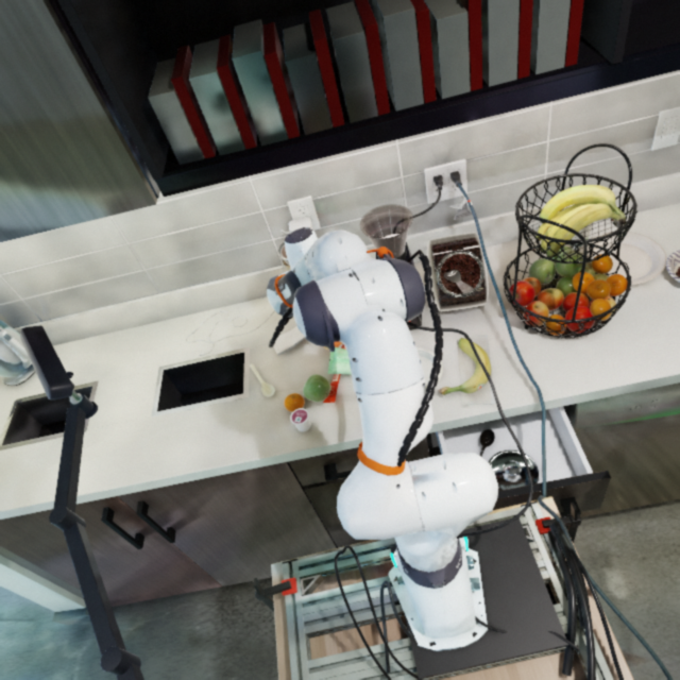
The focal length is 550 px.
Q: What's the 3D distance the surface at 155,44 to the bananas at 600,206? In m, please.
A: 1.05m.
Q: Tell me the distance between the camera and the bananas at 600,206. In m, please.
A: 1.24m.
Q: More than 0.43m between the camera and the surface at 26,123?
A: Yep.
